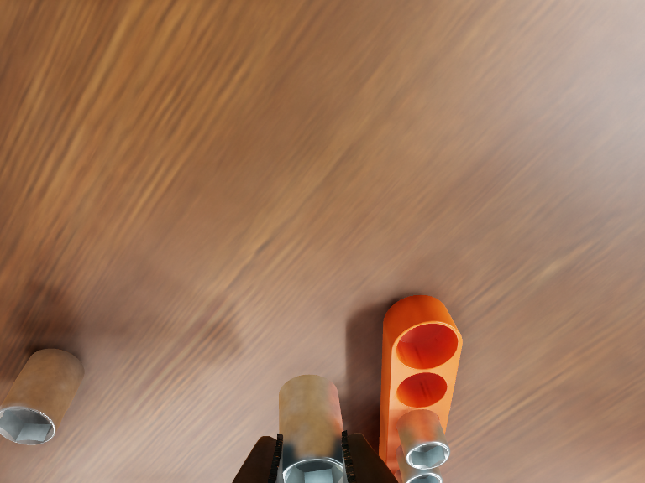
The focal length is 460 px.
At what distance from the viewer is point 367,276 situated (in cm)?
12.4

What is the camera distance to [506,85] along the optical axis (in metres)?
0.102

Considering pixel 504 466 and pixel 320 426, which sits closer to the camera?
pixel 320 426

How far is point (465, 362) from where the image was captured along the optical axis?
0.472ft

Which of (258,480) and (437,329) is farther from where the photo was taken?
(437,329)

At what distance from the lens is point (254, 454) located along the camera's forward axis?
0.271 ft

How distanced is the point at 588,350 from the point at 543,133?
7.5cm

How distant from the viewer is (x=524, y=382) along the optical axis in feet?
0.495

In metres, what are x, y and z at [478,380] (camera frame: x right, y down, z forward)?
(0.049, 0.044, 0.148)

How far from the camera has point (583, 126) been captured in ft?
0.355

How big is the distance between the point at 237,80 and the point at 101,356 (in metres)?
0.089

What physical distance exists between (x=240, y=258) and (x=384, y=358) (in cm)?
5.2

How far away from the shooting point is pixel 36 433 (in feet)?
0.387

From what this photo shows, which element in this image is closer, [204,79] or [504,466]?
[204,79]

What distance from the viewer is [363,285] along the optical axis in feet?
0.411

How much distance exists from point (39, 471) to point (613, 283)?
0.632ft

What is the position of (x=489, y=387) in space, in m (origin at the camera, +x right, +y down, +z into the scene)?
(0.053, 0.047, 0.151)

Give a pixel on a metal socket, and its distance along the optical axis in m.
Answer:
[44,373], 0.118 m
